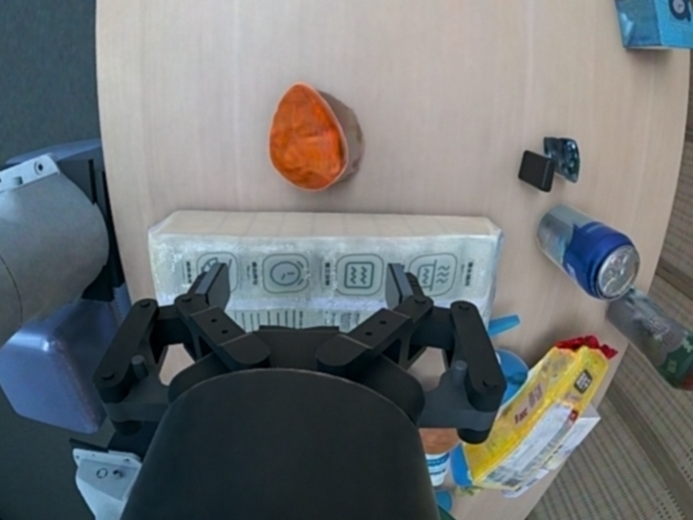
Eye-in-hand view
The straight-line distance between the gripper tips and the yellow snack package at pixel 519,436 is 32.0 cm.
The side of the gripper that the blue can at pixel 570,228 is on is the right.
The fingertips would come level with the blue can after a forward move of 10.8 cm.
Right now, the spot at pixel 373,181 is 17.6 cm from the gripper tips.
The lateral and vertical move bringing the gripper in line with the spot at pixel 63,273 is 24.8 cm to the left and 5.2 cm down.
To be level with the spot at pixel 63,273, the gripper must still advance 9.1 cm.
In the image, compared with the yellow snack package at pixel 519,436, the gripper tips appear higher.
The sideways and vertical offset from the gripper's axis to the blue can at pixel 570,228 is 24.5 cm to the right and 1.1 cm down.
